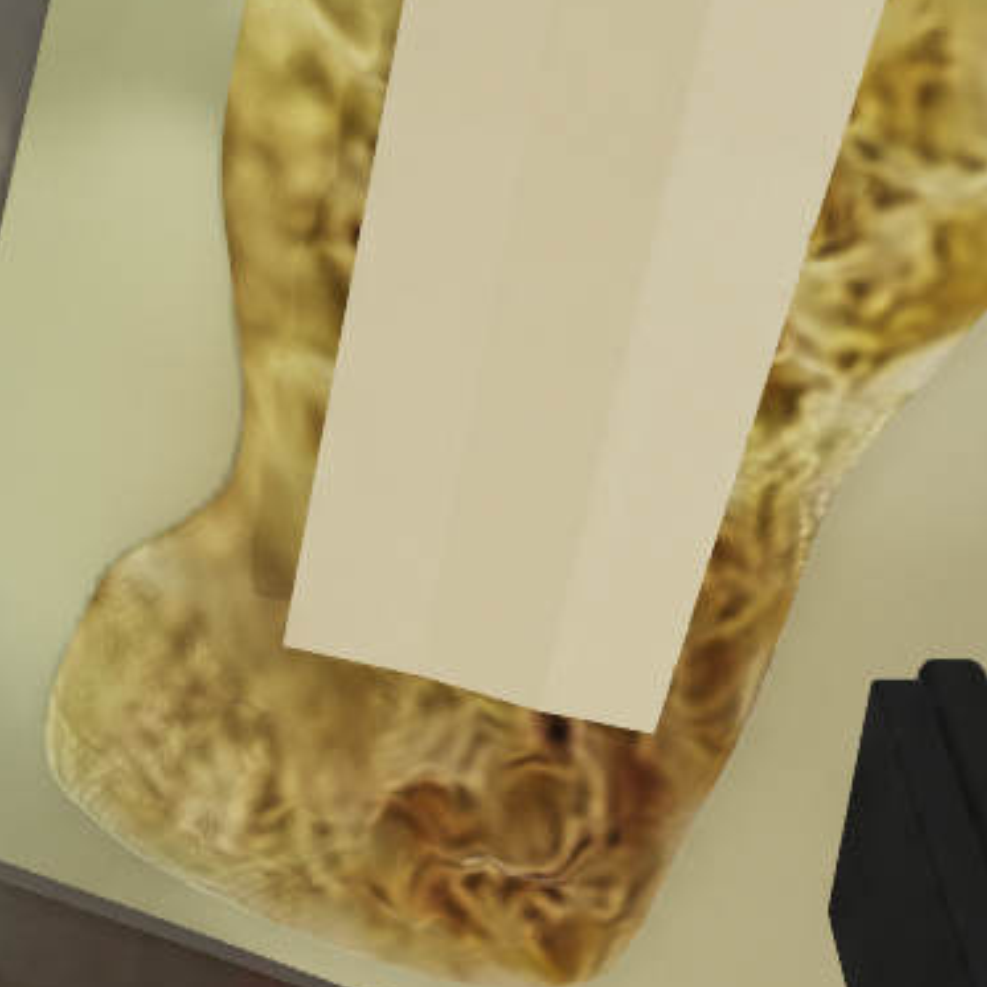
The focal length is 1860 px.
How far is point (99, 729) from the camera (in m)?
0.25
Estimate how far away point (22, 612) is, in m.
0.26
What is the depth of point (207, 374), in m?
0.23
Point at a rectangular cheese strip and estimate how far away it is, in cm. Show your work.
Pixel: (535, 398)
Edges: (362, 226), (785, 320)
Apparent size = √((785 − 362)² + (320 − 226)²) = 433 px
Real size ≈ 4.7 cm
Distance = focal length × real size ÷ apparent size = 1860 × 4.7 ÷ 433 = 20.2 cm
